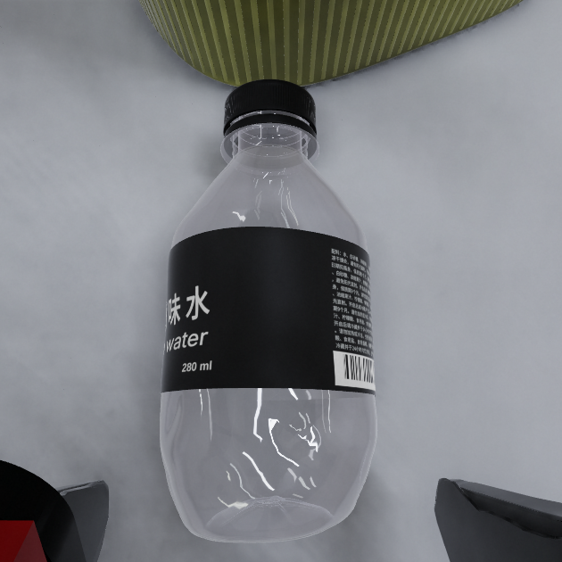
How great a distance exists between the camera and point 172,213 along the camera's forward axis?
20.4cm

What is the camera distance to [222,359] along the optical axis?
5.01 inches

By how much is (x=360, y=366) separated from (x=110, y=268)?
10.9 cm

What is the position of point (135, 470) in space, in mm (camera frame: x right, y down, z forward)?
(-51, 66, 179)

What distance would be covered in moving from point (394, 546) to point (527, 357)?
8.1 cm

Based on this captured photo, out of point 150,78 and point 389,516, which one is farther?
point 150,78

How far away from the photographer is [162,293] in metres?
0.195

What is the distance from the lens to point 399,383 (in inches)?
7.31

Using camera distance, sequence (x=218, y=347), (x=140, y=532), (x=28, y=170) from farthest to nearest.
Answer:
(x=28, y=170) → (x=140, y=532) → (x=218, y=347)

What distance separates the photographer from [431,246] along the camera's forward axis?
0.199 metres

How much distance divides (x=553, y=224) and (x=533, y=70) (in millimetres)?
69

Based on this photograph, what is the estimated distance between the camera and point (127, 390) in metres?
0.186

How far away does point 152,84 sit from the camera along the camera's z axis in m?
0.219

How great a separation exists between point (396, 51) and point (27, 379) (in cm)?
19.3

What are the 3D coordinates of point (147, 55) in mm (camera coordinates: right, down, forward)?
(-58, -97, 223)

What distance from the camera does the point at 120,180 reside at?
8.17 inches

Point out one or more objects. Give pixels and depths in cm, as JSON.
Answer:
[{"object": "plastic bottle", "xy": [267, 346], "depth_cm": 12.7}]
